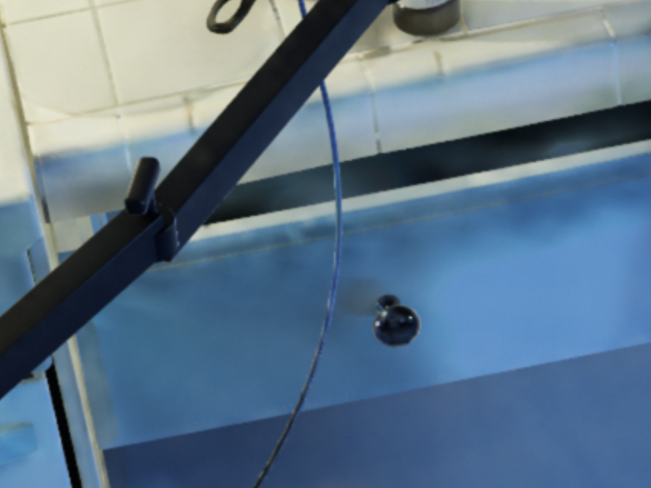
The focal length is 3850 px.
Operator: How far away from the viewer does the spot at pixel [166, 369] sit? In m, please. Answer in a sentence.
Robot: The camera is 2.42 metres from the spot at pixel [166, 369].
Operator: what is distance of the spot at pixel [504, 465] to the camera
In m, please. Tell me briefly.
Robot: Around 2.62 metres.
Operator: From the camera's point of view, is the spot at pixel [650, 179] more than 1 metre away?
Robot: Yes
Operator: From where this photo was taken, how far away is the spot at pixel [284, 169]? In m, please. Tell me briefly.
Robot: 2.41 metres or so.
